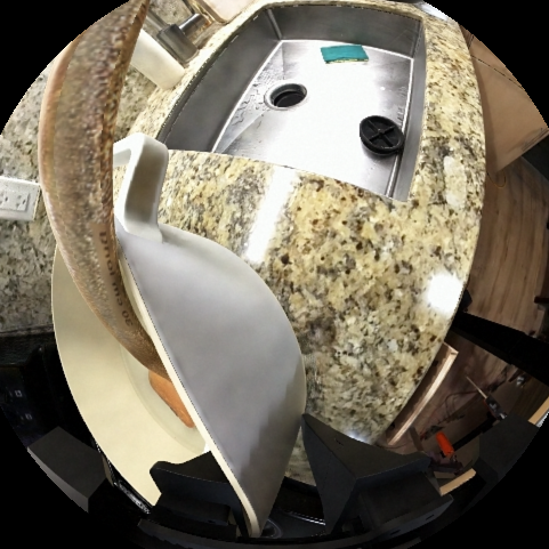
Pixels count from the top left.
### Camera distance of the white soap bottle seen at column 166, row 74 (cm)? Round it.
23 cm.

### Out of point column 156, row 109 and point column 309, row 272, which one is the farther away?
Point column 156, row 109.

### So how far away from us is the black sink drain stopper seen at column 381, row 134 in this picture (cm)? Round it.
28 cm.

### Report the depth value at point column 166, row 151. In cm, please. Round it.
7 cm.

